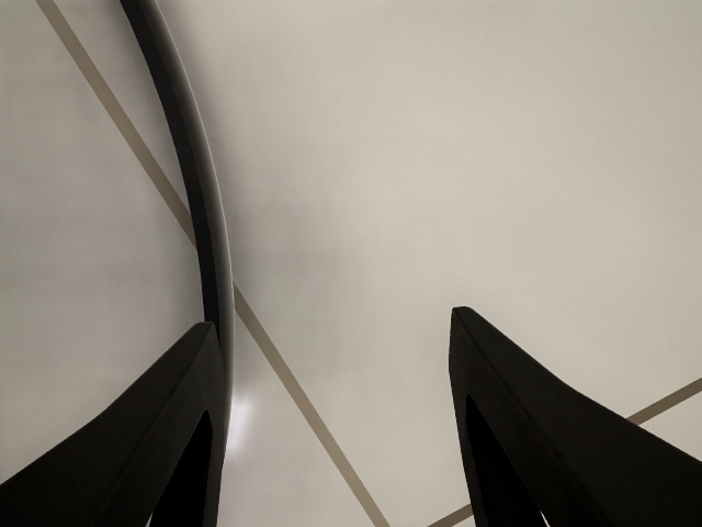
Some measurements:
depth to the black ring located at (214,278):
0.14 m
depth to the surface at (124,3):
0.13 m
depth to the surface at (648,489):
0.06 m
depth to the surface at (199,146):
0.13 m
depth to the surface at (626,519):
0.06 m
